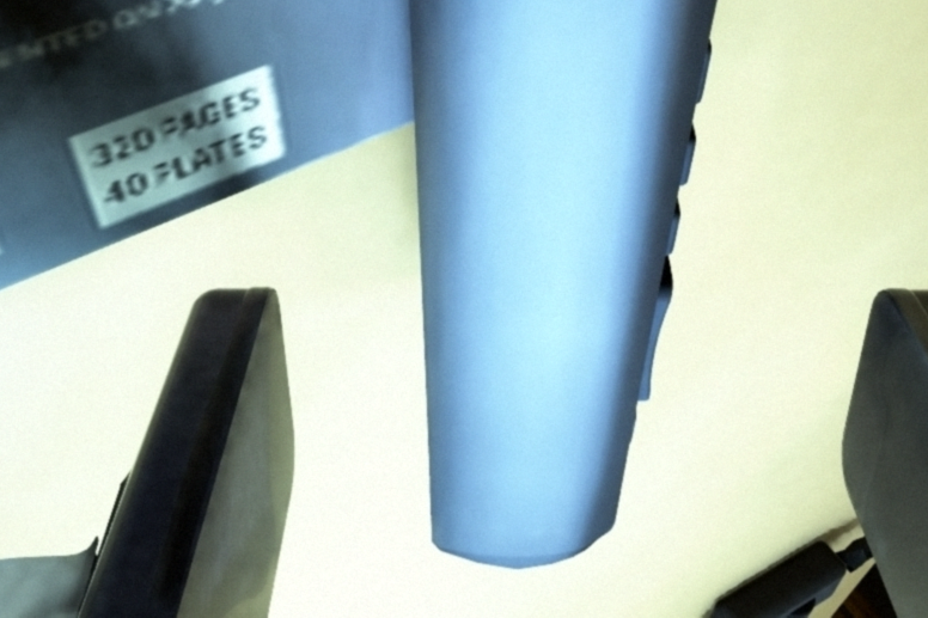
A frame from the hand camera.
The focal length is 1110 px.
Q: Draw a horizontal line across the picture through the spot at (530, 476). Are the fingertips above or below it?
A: above
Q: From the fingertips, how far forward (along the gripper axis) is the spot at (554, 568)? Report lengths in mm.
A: 108
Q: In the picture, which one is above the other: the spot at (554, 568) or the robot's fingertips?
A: the robot's fingertips
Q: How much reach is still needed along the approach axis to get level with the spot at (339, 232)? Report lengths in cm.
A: 4.8
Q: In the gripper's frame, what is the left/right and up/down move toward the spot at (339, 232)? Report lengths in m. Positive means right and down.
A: -0.027, 0.018
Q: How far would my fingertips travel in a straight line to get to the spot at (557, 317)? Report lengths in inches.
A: 0.2
